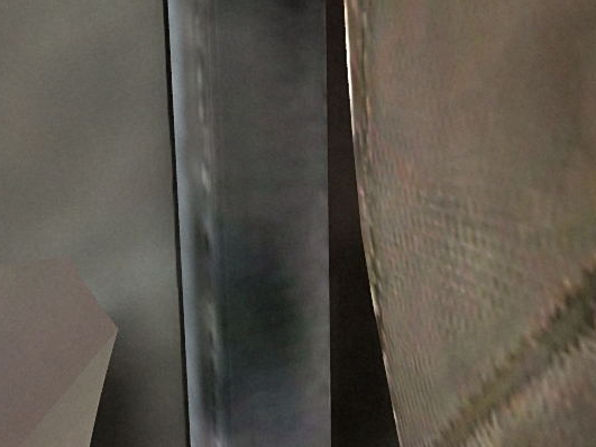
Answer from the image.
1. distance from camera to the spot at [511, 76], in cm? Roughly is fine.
In this image, the depth of the spot at [511, 76] is roughly 9 centimeters.
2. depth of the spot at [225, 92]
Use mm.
The depth of the spot at [225, 92] is 110 millimeters.
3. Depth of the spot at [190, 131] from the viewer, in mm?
From the lens, the spot at [190, 131] is about 120 millimeters away.
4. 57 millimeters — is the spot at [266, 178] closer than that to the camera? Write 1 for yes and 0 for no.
0
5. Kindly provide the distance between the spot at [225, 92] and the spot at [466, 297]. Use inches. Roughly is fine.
Straight-line distance, the spot at [225, 92] to the spot at [466, 297]: 2 inches.
